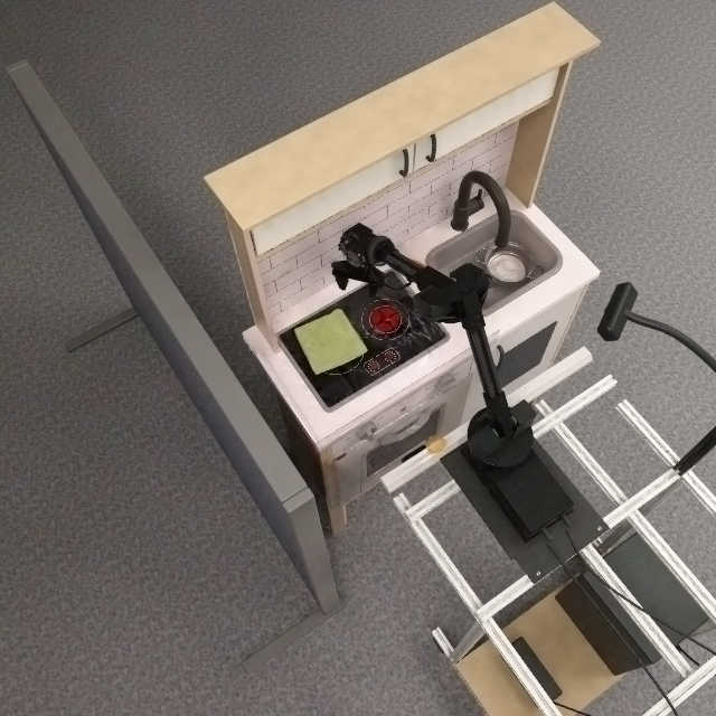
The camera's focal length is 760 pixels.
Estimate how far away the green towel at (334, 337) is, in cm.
145.2
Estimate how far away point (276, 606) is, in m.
1.836
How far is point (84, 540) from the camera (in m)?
1.919
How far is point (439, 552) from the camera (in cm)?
127.6
